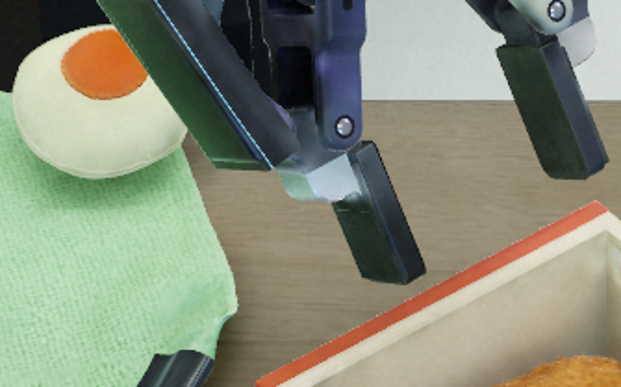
need distance the spot at pixel (76,6) to the spot at pixel (477,23)
[millimetres]
Answer:
approx. 353 mm
Range to the spot at pixel (605,347)? [millimetres]
Answer:
approx. 1051 mm
Which is closer: the spot at pixel (584,334), the spot at pixel (382,4)?
Answer:
the spot at pixel (584,334)
distance from camera to the spot at pixel (76,6)? [millimetres]
Answer:
approx. 2039 mm
Figure out the depth difference between the spot at pixel (477,23) and the closer spot at pixel (366,317)
[millimetres]
Answer:
approx. 1178 mm
Where along the depth axis is the spot at pixel (158,217), counting from the camera? [millimetres]
Answer:
approx. 1164 mm
